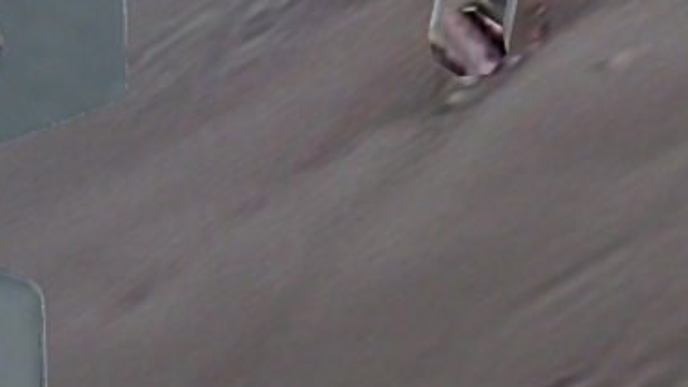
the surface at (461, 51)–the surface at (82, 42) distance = 55.0 cm
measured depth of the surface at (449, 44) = 101.4 cm
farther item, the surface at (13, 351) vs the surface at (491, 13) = the surface at (491, 13)
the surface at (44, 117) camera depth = 47.1 cm
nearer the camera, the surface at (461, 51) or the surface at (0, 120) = the surface at (0, 120)
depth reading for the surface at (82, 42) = 46.8 cm
